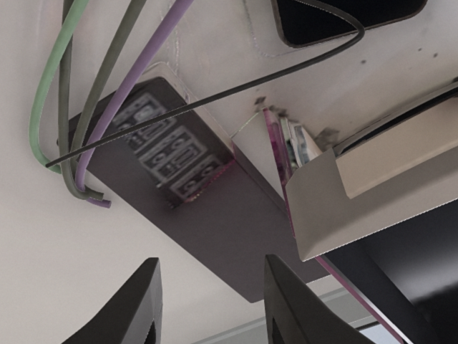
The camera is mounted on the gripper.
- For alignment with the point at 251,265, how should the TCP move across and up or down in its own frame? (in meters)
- 0.034 m to the right / 0.171 m down.
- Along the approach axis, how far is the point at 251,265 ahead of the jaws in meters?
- About 0.199 m.
